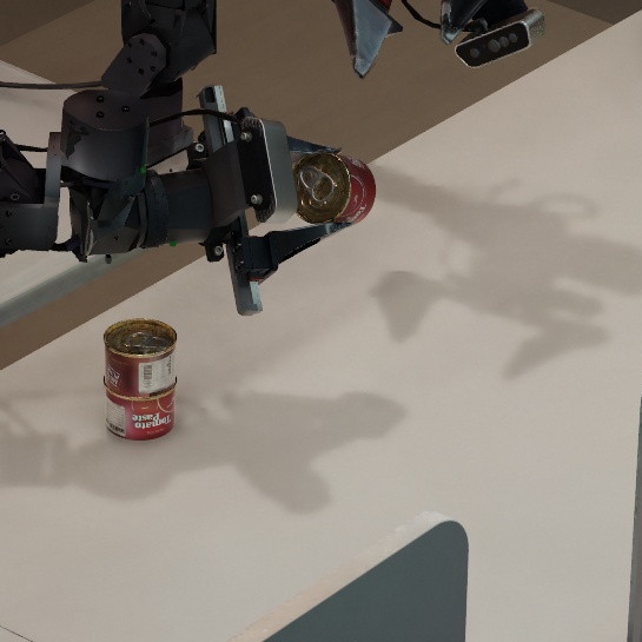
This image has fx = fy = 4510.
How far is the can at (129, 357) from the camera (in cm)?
335.0
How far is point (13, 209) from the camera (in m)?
3.211
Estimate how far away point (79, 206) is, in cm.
322.8
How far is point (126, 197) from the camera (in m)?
3.217
